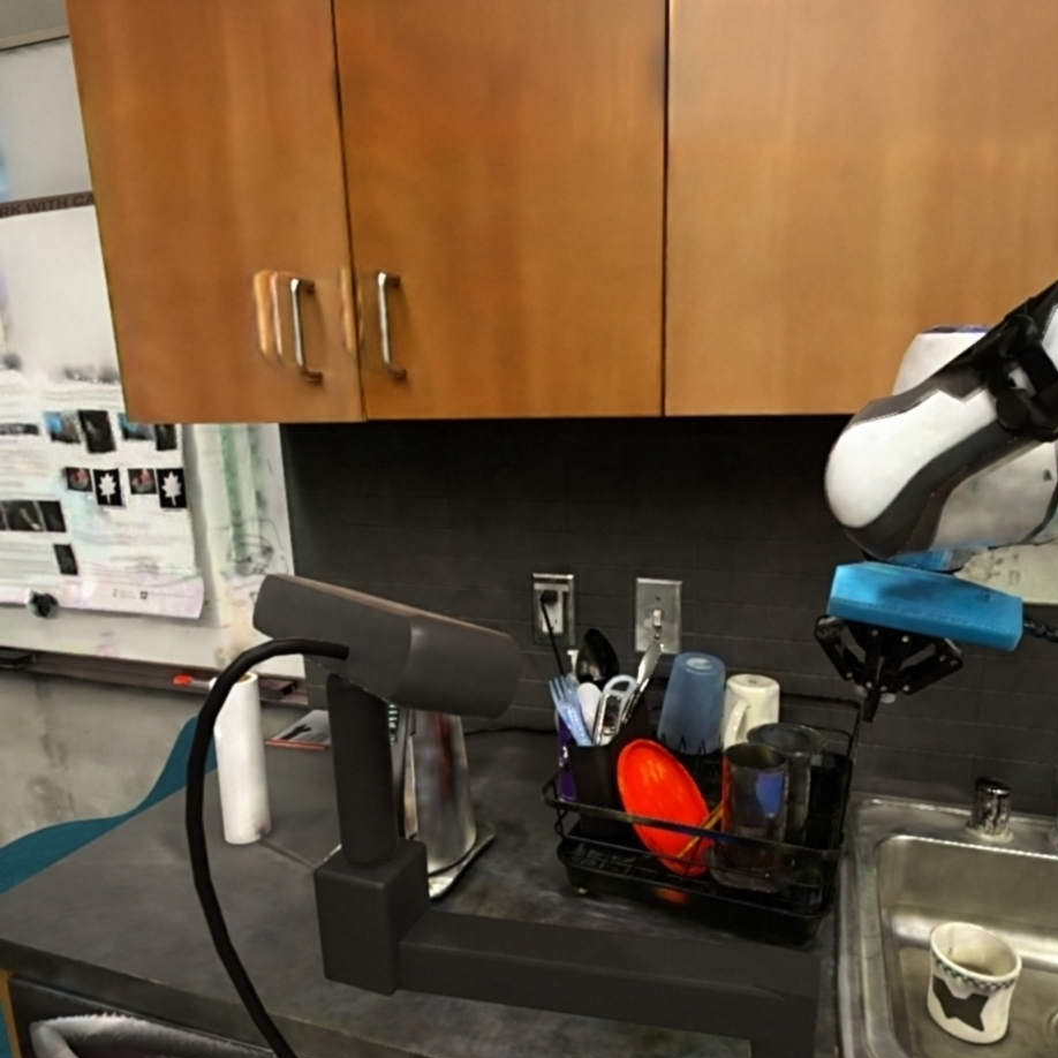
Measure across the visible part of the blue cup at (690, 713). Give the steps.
Actual size: about 14.1 cm
Edge pixels: (686, 753), (697, 652)
Size in the image = sqrt((697 - 686)^2 + (753 - 652)^2) = 102 px
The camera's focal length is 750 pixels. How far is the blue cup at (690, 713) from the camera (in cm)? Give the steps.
Depth = focal length * actual size / size in the image = 750 * 14.1 / 102 = 103.7 cm
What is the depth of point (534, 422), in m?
1.10
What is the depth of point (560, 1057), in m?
0.61
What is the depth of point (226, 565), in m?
1.52
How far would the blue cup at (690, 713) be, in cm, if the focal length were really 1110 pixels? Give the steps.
Depth = focal length * actual size / size in the image = 1110 * 14.1 / 102 = 153.4 cm
